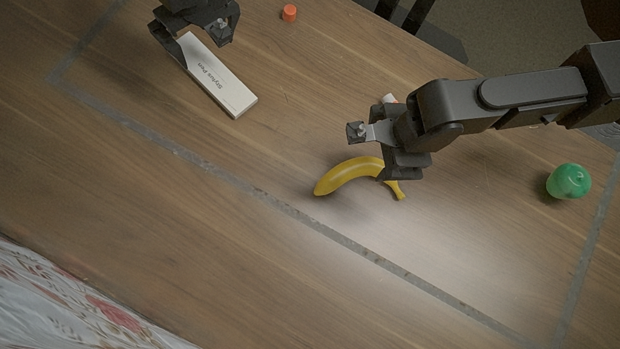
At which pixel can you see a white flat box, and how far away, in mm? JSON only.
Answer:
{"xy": [222, 88], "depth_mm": 852}

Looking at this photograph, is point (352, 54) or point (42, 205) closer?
point (42, 205)

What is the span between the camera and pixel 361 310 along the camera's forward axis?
30.75 inches

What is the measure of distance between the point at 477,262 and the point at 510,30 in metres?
1.649

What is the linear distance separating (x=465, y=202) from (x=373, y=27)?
0.410 m

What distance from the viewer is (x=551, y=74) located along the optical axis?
59.6cm

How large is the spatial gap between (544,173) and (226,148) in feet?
2.083

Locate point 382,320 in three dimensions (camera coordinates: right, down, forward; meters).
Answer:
(0.125, 0.253, 0.781)

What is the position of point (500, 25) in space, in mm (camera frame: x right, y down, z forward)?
(891, -696, 2113)

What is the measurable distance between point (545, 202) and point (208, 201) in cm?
65.4

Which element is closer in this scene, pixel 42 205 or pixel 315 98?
pixel 42 205

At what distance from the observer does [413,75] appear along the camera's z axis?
3.079ft

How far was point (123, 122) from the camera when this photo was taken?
82.0 cm

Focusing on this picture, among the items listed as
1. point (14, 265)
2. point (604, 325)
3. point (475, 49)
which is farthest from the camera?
point (475, 49)

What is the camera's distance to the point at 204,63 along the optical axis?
862 mm

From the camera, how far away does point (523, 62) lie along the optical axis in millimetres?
2069

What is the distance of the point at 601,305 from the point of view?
84.7 centimetres

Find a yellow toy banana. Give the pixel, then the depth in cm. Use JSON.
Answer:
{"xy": [336, 176], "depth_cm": 81.3}

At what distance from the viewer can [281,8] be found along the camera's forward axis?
3.087ft
